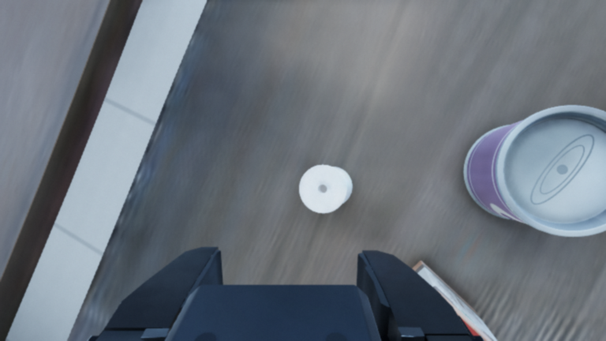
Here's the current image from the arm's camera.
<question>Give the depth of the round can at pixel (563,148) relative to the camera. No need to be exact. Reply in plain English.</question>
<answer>6 in from the camera.</answer>
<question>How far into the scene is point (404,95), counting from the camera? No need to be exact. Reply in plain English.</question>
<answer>Looks like 9 in.</answer>
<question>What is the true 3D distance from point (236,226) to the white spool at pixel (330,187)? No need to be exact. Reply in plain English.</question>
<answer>They're about 4 in apart.</answer>
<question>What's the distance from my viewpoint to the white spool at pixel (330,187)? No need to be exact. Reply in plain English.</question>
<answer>Close to 8 in.</answer>
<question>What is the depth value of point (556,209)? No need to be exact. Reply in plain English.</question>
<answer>Roughly 6 in.</answer>
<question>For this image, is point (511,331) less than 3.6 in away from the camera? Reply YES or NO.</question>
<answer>NO.</answer>
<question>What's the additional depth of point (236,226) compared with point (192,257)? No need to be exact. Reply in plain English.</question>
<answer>Around 6 in deeper.</answer>
